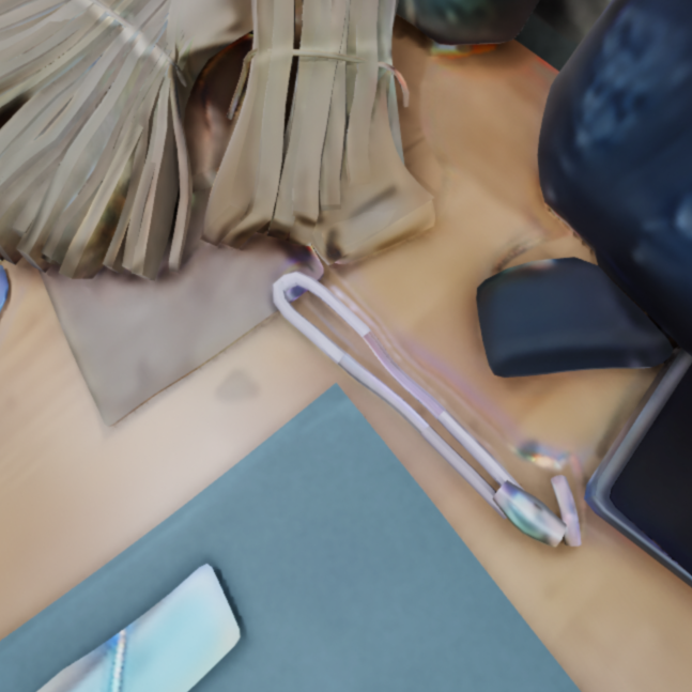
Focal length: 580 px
depth of point (33, 650)	19 centimetres
range point (150, 182) to the small black block at (564, 337)	16 centimetres
farther target (point (120, 340), point (669, 646))	point (120, 340)
point (664, 405) / point (120, 340) distance	20 centimetres
estimated depth of point (418, 524)	20 centimetres
